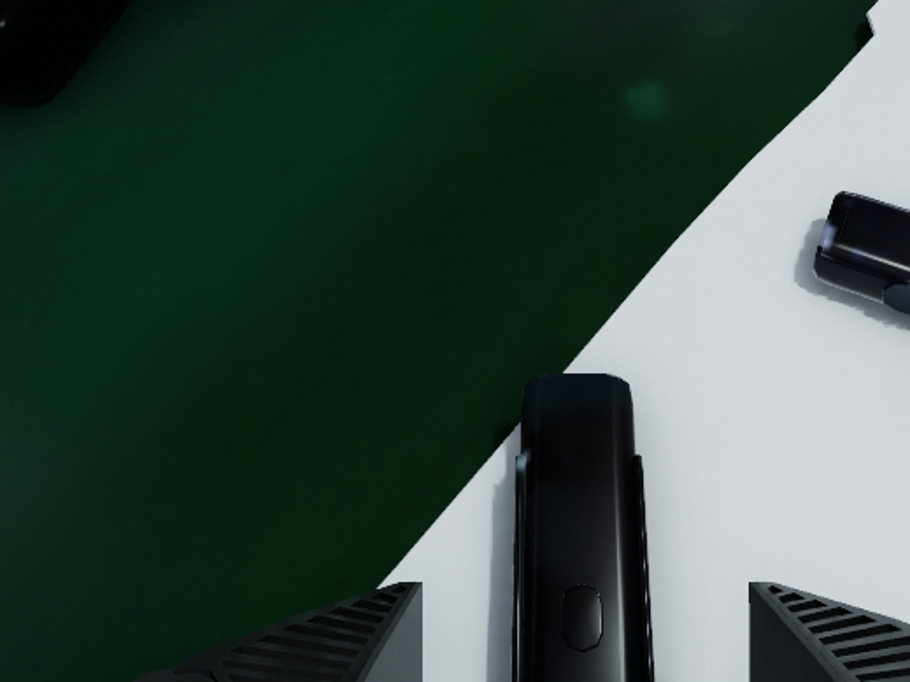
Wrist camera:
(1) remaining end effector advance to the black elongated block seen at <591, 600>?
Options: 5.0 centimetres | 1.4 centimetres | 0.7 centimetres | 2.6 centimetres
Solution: 2.6 centimetres
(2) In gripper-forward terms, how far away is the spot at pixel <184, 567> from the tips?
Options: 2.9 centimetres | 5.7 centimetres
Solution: 5.7 centimetres
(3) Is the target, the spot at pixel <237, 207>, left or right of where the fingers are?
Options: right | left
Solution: left
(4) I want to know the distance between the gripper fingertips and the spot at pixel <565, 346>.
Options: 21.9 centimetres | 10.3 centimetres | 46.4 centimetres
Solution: 10.3 centimetres
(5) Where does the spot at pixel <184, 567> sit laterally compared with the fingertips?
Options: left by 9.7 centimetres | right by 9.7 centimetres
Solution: left by 9.7 centimetres
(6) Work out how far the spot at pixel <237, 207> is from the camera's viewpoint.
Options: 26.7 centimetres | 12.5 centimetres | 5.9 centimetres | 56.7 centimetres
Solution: 26.7 centimetres
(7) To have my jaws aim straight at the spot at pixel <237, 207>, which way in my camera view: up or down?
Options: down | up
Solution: up
